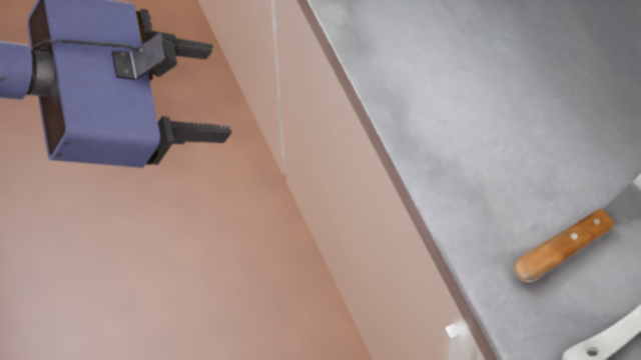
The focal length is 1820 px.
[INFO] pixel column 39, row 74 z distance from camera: 1.5 metres
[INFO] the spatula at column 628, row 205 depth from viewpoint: 1.8 metres
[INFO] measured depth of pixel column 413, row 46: 1.9 metres
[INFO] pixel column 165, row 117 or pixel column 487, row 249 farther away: pixel column 487, row 249
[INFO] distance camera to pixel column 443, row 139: 1.8 metres
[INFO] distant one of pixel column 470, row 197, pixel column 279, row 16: pixel column 279, row 16
